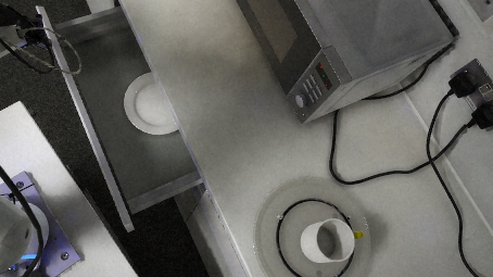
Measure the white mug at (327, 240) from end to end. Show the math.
Real size ~ 11.4 cm
Endpoints: (300, 240), (354, 240)
Size in pixels = 354 - 300 = 54 px
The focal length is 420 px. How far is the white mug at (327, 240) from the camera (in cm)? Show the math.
Distance from the camera = focal length * real size / size in pixels = 420 * 11.4 / 54 = 88.7 cm
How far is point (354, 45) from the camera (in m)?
0.83
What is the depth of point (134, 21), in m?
1.05
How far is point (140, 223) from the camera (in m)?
1.74
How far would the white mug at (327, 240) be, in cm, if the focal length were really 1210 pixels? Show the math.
Distance from the camera = focal length * real size / size in pixels = 1210 * 11.4 / 54 = 255.4 cm
